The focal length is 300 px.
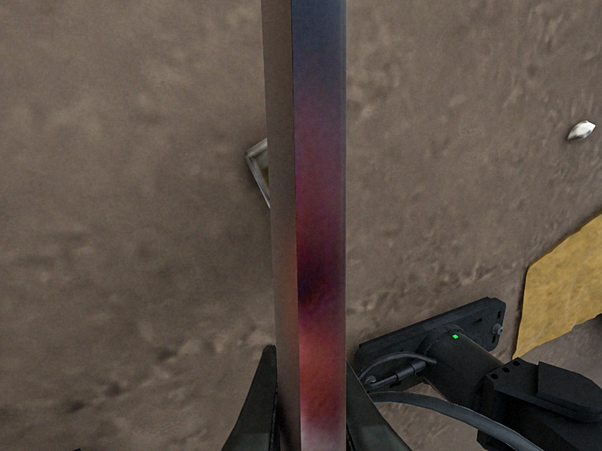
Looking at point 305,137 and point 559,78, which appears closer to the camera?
point 305,137

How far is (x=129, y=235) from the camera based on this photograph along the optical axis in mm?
184

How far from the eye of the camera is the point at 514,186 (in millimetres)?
322

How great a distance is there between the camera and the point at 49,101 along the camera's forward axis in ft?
0.491

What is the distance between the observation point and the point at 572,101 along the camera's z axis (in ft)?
1.043

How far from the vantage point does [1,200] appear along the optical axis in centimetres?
15.3

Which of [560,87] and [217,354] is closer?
[217,354]

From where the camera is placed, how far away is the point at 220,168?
195 mm

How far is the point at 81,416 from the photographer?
206 mm

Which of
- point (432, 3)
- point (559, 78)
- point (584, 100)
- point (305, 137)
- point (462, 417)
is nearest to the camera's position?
point (305, 137)

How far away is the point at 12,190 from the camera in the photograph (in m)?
0.154

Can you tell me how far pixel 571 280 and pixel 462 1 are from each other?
39.0cm

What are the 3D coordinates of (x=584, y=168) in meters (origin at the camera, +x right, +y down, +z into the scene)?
(0.334, -0.068, 0.364)

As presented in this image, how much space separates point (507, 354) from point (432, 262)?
0.244m

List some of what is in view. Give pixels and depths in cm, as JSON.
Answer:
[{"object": "yellow sacking", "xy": [585, 259], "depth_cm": 41.2}, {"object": "long thin plate", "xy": [320, 425], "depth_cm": 5.2}]

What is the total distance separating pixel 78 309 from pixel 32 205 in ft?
0.227

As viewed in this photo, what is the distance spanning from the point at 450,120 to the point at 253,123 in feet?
0.573

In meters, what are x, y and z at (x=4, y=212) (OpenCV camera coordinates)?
(-0.160, -0.007, 0.155)
